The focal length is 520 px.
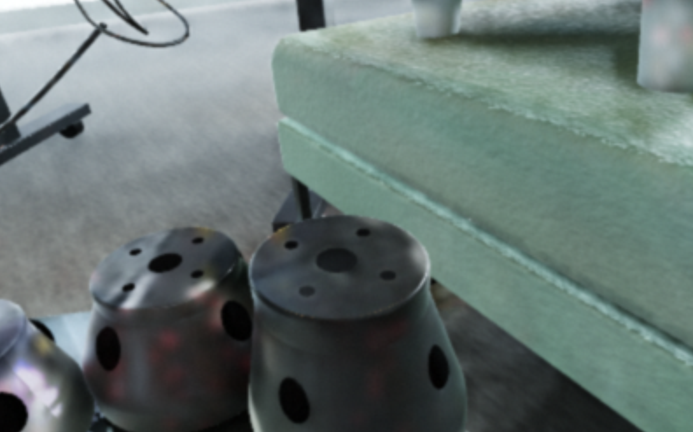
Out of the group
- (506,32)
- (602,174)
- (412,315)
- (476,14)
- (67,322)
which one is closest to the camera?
(412,315)

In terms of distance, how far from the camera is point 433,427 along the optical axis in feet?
0.50

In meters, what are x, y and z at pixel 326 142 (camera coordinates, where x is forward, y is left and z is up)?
(0.502, 0.018, 0.070)

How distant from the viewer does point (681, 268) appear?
0.22 m

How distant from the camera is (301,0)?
3.056 feet

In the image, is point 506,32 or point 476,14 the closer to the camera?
point 506,32

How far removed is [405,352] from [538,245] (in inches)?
6.91

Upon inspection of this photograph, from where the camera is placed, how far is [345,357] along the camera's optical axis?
13.8 cm

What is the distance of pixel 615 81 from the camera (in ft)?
1.02

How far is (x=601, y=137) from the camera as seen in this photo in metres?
0.24

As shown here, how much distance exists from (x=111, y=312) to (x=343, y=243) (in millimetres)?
90

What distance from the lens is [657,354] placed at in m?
0.24

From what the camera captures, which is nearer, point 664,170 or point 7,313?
point 7,313

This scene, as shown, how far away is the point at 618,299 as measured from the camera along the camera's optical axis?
25.4 centimetres

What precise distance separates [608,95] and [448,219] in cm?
13.0

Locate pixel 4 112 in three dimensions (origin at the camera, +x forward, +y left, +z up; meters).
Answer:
(1.263, 0.784, 0.236)

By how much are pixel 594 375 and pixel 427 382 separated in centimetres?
18.5

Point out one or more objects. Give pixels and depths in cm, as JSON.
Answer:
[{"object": "dark tapered cylinder", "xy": [356, 298], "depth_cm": 13.9}, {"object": "dark grey tapered housing", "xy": [184, 322], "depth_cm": 19.0}]
